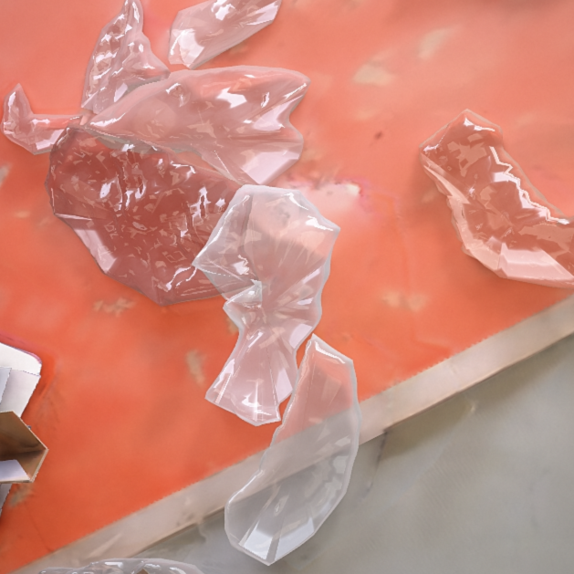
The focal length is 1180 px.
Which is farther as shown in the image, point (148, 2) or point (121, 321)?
point (148, 2)

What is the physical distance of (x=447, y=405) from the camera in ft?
3.684

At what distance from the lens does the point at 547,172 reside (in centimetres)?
122.8

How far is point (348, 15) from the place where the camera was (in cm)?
133.5

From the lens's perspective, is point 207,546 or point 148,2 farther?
point 148,2

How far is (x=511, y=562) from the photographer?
105.3 cm

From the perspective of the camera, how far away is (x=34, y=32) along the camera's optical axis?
1.355m

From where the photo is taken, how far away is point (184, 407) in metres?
1.139

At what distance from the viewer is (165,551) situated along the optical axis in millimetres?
1078

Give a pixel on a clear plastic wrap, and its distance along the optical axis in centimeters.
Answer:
[310, 430], 108.3 centimeters

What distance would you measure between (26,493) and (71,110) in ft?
1.423

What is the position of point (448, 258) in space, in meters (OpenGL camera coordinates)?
(0.163, 0.029, -1.191)

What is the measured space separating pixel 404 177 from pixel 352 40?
18.8 centimetres

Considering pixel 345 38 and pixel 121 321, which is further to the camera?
pixel 345 38

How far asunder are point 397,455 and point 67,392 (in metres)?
0.326

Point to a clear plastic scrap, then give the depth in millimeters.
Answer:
(17, 123), 1269 millimeters

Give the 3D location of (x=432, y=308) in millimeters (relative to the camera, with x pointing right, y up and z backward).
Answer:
(144, -22, -1168)

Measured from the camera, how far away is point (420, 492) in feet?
3.567

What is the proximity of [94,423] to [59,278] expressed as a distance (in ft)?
0.542
